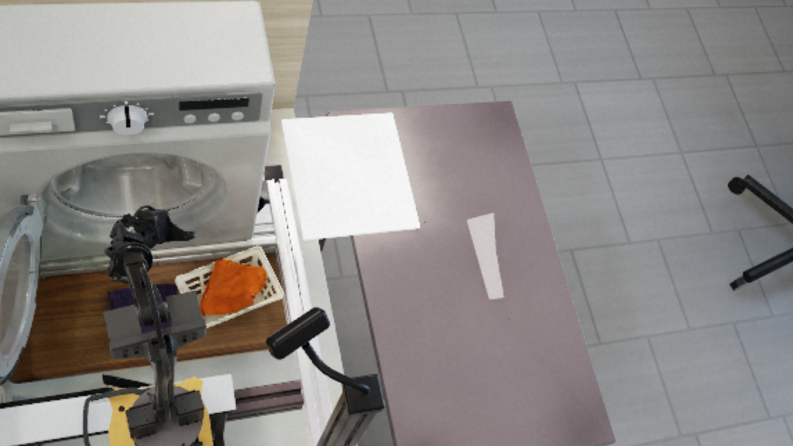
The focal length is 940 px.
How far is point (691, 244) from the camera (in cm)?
299.1
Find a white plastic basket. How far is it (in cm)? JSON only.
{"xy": [257, 254], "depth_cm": 158.5}
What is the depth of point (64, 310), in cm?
150.8
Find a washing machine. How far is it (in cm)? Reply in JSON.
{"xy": [179, 81], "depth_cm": 121.0}
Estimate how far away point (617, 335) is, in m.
2.762
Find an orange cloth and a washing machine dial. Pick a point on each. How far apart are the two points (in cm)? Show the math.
Orange cloth: pixel (247, 283), depth ≈ 158.0 cm
Washing machine dial: pixel (118, 115), depth ≈ 120.5 cm
Difference in the image plane ≈ 25.6 cm
Depth difference = 158.0 − 120.5 = 37.5 cm
Straight-line distance = √(difference in the image plane² + depth difference²) = √(25.6² + 37.5²) = 45.4 cm
